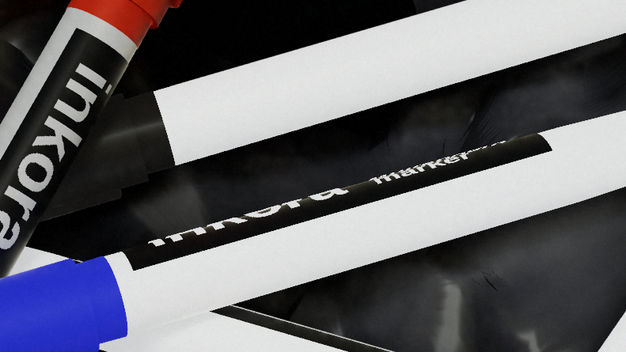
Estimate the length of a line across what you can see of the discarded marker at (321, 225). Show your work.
Real span ≈ 1.3 cm
Edges: (313, 195), (335, 273)
Span in the image = sqrt((335 - 313)^2 + (273 - 195)^2) = 81 px
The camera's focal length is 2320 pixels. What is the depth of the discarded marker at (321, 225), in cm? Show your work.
Depth = focal length * real span / span in the image = 2320 * 1.3 / 81 = 37.2 cm
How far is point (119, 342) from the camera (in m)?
0.376
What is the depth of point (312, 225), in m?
0.370
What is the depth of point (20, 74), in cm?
40.4
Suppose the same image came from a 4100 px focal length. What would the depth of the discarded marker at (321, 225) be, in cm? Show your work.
Depth = focal length * real span / span in the image = 4100 * 1.3 / 81 = 65.8 cm
